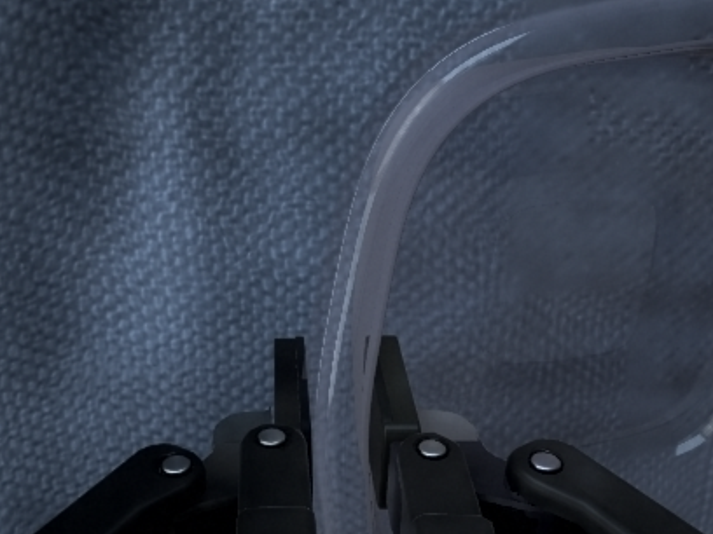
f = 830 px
The range from the camera to point x=14, y=175 is 21cm.
Of point x=226, y=44 and point x=268, y=458, the one farther from the camera is point x=226, y=44.
Point x=268, y=95 has a depth from the camera of 23cm.
The depth of point x=350, y=98 is 24cm.
In camera coordinates, point x=62, y=231 has a depth of 23cm.
The camera's distance to point x=110, y=276 comes out to 24cm.
